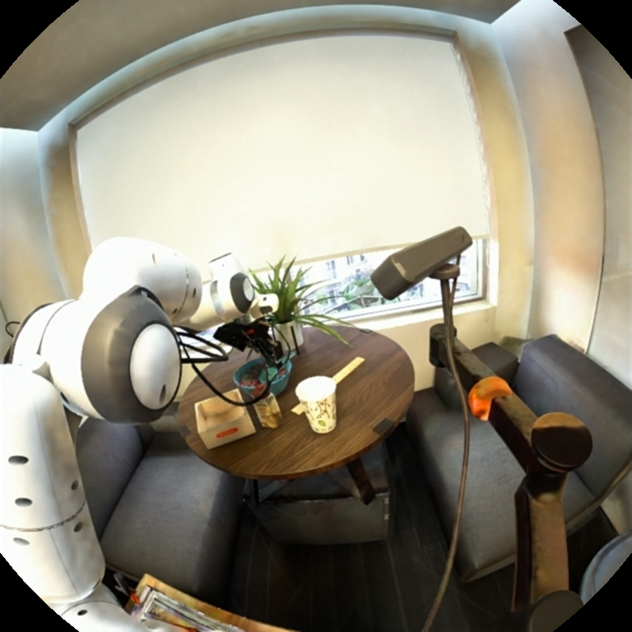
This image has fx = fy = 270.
the point at (258, 425) camera distance - 646 mm
the wooden box @ (219, 426) z distance from camera - 572 mm
the point at (242, 559) observed depth - 1009 mm
Distance (the potted green plant @ (290, 333), the glass spice jar @ (266, 409)) - 372 mm
viewer distance to the paper cup @ (326, 409) - 553 mm
measured depth of the glass spice jar @ (266, 409) - 606 mm
